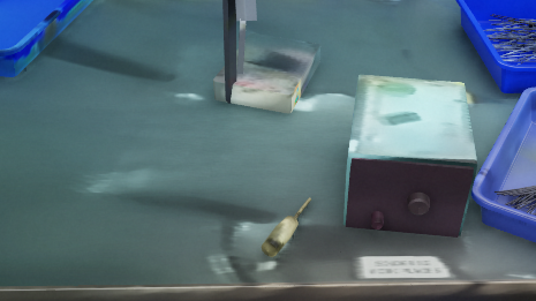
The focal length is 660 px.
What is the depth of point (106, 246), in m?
0.68
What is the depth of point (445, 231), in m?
0.71
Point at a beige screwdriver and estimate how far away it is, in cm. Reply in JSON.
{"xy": [278, 241], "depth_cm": 66.6}
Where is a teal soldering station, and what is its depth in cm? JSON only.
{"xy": [401, 163], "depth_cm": 65.0}
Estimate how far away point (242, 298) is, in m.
0.65
